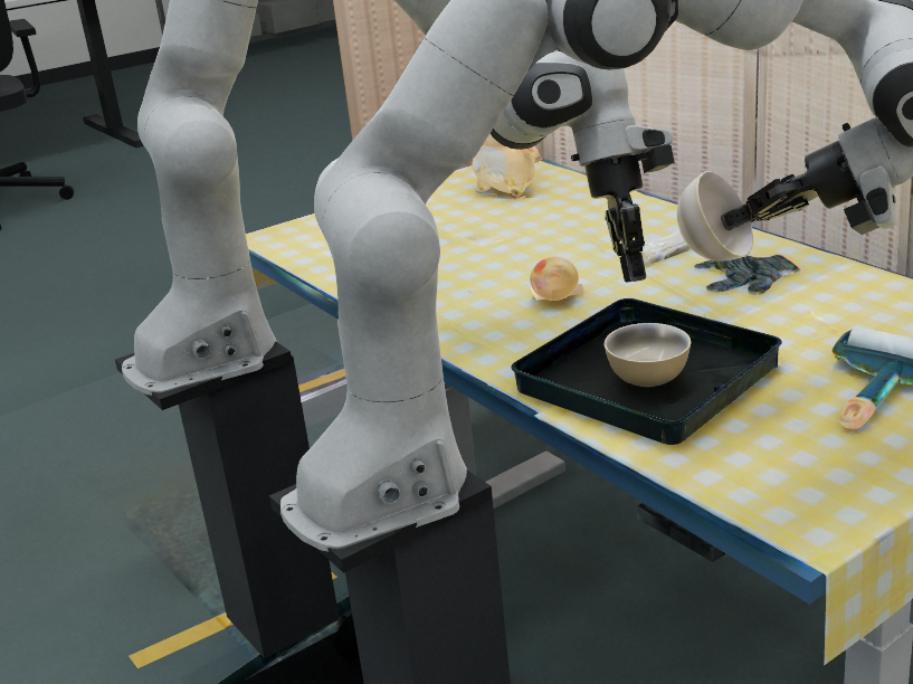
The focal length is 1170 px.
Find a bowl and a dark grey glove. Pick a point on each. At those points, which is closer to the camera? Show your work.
Bowl: at (706, 226), depth ≈ 141.9 cm
Dark grey glove: at (742, 271), depth ≈ 190.6 cm
Compare the depths: 141.9 < 190.6
Answer: bowl
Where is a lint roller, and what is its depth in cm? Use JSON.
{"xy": [895, 359], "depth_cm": 156.8}
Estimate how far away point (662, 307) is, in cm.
174.3
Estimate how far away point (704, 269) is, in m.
1.95
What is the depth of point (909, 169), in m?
1.42
